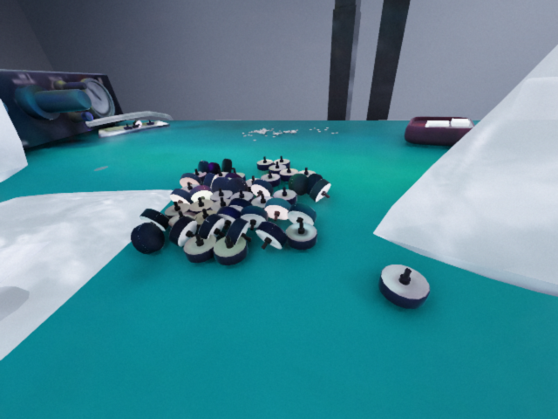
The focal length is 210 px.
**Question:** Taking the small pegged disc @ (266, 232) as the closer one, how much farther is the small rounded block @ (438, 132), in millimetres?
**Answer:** 63

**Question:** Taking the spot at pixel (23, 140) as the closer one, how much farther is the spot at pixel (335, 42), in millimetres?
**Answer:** 274

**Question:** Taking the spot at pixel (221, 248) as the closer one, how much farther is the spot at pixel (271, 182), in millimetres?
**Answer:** 33

